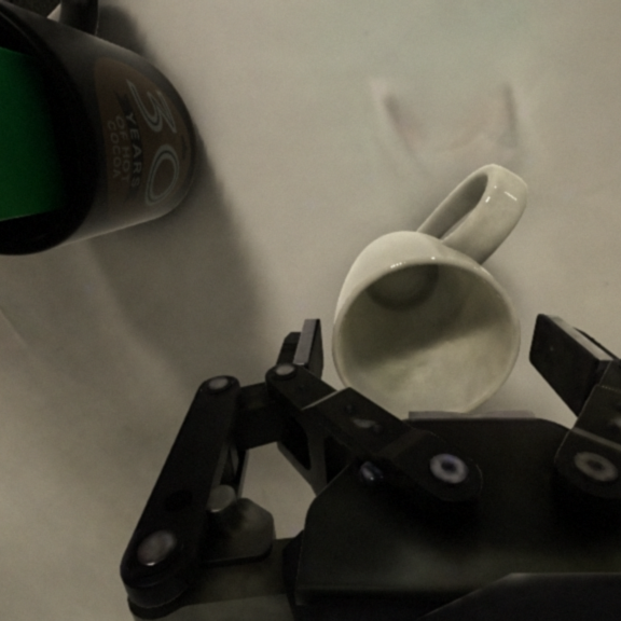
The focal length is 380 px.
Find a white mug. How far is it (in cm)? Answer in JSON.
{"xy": [415, 326], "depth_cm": 21.8}
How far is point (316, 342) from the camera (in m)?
0.138
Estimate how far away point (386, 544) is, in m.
0.062
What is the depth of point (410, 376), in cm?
18.2
